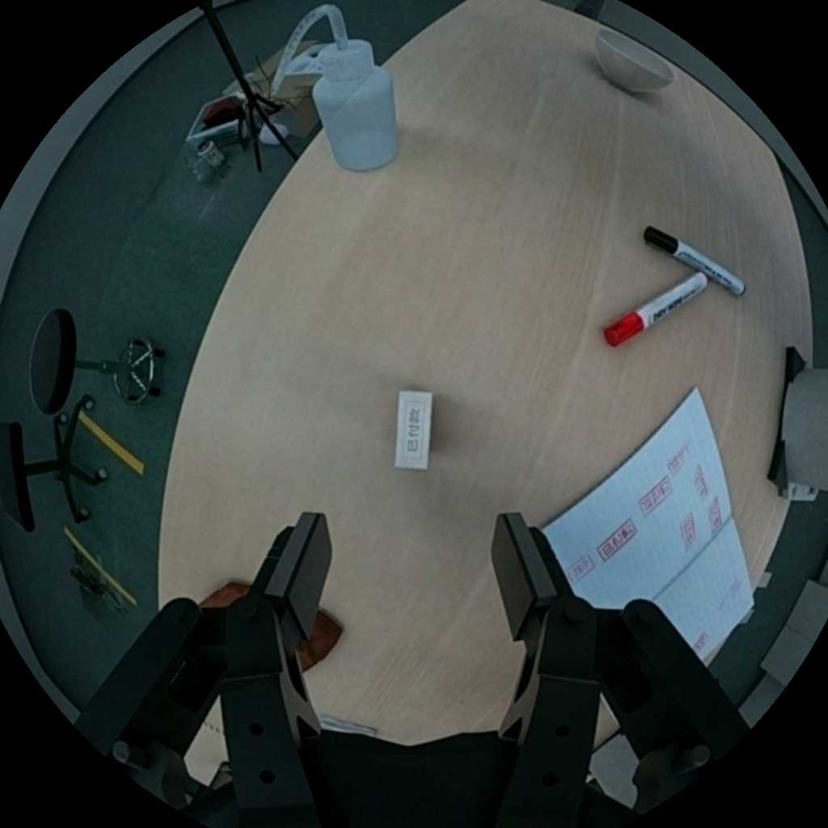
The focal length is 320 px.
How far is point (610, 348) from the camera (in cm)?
20.1
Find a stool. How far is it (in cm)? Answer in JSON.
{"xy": [54, 392], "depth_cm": 46.7}
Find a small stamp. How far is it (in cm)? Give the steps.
Pixel: (408, 449)
Opposite edges: (411, 468), (416, 391)
Apparent span = sqrt((416 - 411)^2 + (468 - 391)^2) = 77 px
True span ≈ 3.4 cm
Distance = focal length * true span / apparent span = 320 * 3.4 / 77 = 14.1 cm
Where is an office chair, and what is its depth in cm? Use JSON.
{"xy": [101, 475], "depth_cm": 93.6}
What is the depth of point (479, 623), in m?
0.208
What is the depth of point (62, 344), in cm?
46.4
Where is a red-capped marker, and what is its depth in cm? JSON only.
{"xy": [695, 286], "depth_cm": 18.1}
